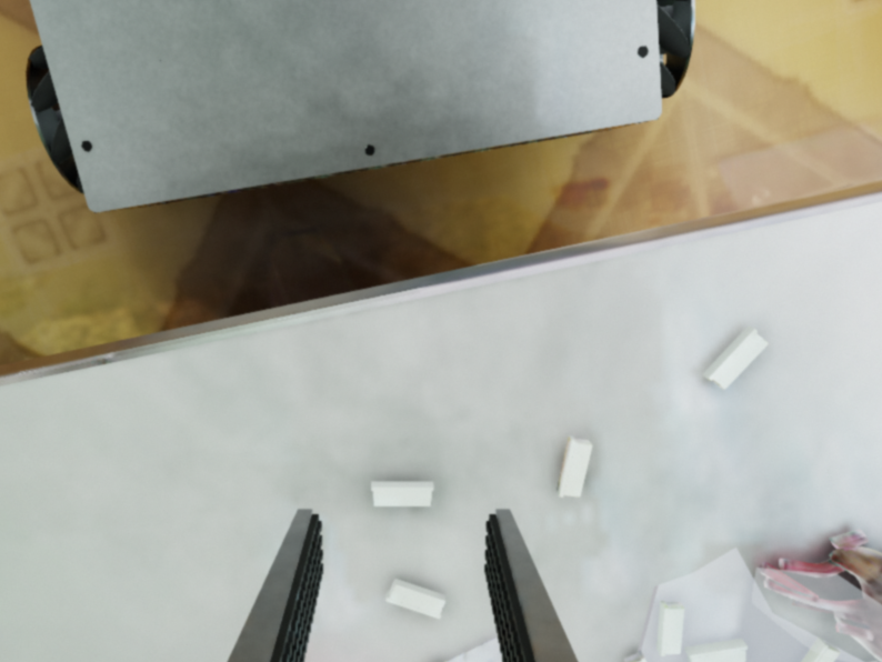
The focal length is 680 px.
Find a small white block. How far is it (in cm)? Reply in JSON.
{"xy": [724, 649], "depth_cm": 26.5}
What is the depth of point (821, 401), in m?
0.242
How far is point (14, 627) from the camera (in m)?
0.263
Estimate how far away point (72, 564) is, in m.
0.256
